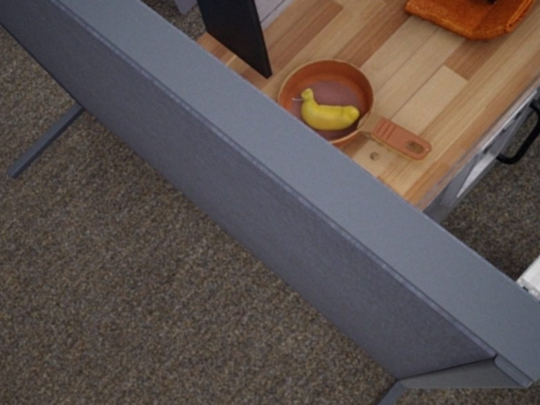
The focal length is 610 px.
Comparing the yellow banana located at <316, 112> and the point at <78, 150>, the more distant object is the point at <78, 150>.
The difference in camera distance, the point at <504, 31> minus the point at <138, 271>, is -538 millimetres.
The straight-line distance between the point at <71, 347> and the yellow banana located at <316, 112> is 739 millimetres.
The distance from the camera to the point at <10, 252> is 1165 millimetres.
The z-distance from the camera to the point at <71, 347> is 1090 millimetres.
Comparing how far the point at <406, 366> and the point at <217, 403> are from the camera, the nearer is the point at <406, 366>.
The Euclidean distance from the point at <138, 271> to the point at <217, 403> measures 284 millimetres.
